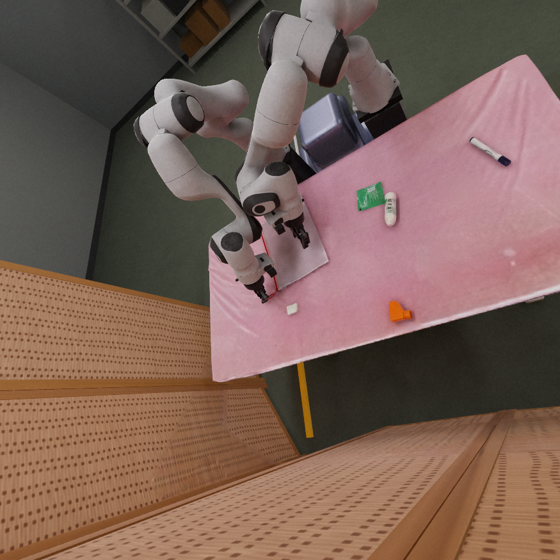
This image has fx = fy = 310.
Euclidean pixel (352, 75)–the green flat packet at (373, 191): 16 inches
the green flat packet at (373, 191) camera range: 41 inches
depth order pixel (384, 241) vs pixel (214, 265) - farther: Pixel (214, 265)
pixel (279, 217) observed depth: 38 inches
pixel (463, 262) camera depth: 33 inches
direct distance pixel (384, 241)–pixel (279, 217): 14 inches
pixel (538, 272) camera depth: 28 inches
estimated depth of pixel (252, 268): 39 inches
